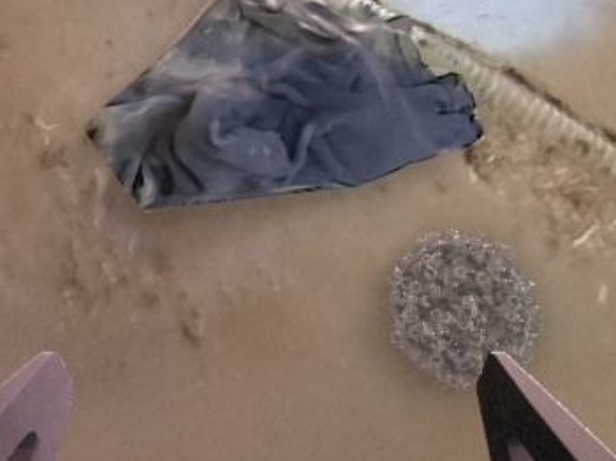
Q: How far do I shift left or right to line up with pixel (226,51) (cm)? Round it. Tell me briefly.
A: My estimate is 4 cm left.
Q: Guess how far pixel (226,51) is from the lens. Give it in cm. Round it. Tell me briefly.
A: It's roughly 28 cm from the lens.
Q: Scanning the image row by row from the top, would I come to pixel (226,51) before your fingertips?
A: Yes.
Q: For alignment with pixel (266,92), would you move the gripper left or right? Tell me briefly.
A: Going by the photo, left.
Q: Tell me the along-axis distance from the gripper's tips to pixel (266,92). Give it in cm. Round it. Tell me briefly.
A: 19 cm more.
